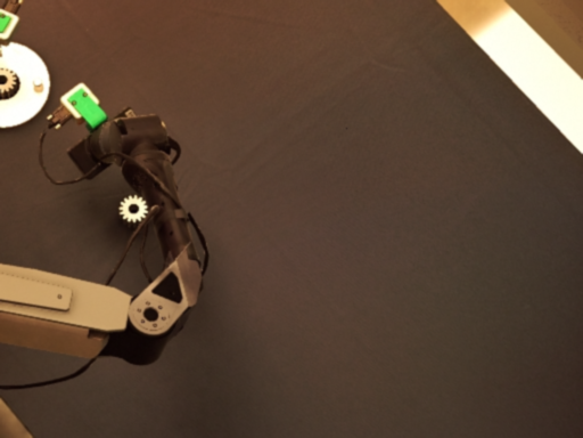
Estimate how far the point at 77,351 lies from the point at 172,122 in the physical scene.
around 61 centimetres

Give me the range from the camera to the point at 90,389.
around 286 centimetres

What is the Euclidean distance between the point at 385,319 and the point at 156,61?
around 52 centimetres

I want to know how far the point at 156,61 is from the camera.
around 304 centimetres

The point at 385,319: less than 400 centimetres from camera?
yes

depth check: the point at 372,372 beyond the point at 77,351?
yes

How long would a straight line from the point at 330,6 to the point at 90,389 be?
around 70 centimetres

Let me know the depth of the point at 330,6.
around 308 centimetres

